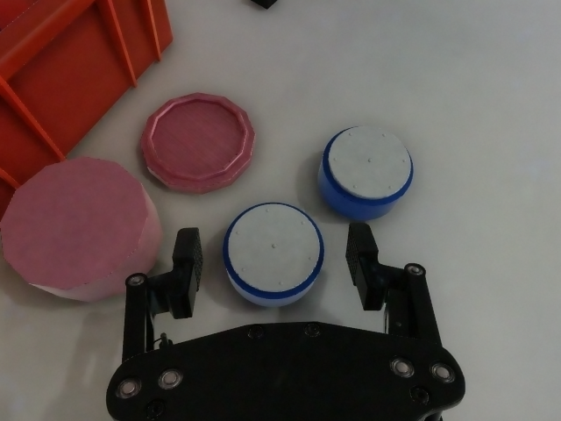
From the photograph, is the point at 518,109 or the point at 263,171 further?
the point at 518,109

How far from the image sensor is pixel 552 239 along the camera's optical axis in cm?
20.2

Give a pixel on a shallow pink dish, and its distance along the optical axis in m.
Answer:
[188,160], 0.203 m

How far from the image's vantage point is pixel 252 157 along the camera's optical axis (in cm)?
21.1

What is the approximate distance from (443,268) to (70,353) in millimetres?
174

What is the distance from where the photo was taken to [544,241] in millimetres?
201

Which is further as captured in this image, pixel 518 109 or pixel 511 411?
pixel 518 109

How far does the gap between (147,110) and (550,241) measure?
0.224m

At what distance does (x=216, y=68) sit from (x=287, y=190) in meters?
0.090

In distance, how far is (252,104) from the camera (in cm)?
22.7

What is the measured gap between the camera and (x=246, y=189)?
0.673 feet

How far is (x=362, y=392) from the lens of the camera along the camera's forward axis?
0.322 feet

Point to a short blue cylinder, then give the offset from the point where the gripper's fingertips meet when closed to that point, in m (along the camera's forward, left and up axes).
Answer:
(285, 252), offset (0.005, -0.004, -0.002)

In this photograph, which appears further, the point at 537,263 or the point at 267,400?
the point at 537,263

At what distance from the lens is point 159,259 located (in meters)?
0.189

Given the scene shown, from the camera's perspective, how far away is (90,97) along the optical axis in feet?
0.659

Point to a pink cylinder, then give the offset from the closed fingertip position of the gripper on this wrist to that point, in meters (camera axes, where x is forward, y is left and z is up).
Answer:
(61, 246), offset (-0.003, 0.086, 0.001)

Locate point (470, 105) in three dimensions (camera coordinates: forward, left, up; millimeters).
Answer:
(233, -112, 62)

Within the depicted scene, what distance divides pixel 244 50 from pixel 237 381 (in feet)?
0.658

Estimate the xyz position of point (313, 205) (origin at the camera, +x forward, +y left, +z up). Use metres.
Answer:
(0.203, -0.017, 0.002)
